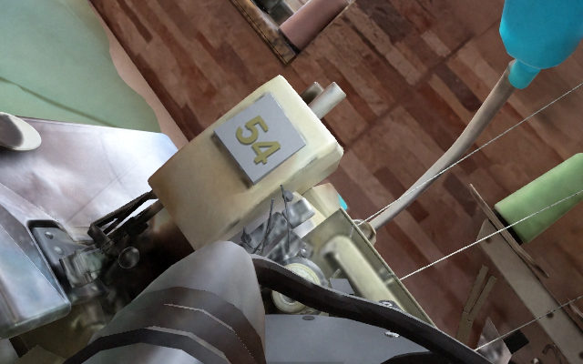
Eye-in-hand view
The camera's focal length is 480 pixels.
Q1. I need to center on the cream thread stand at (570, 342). Shift left or right?
A: right B: left
A1. A

Q2. to point at the tweezers how must the gripper move in left right and up down
A: left: 18.4 cm, down: 12.2 cm B: right: 18.4 cm, down: 12.2 cm C: right: 18.4 cm, up: 12.2 cm D: left: 18.4 cm, up: 12.2 cm
A2. B

Q3. Estimate the left/right move needed to align the gripper with pixel (95, 211).
A: left: 11.6 cm B: right: 11.6 cm
A3. A

Q4. how far sideways is pixel (557, 211) from the tool tip
A: left: 26.7 cm B: right: 26.7 cm
A4. B

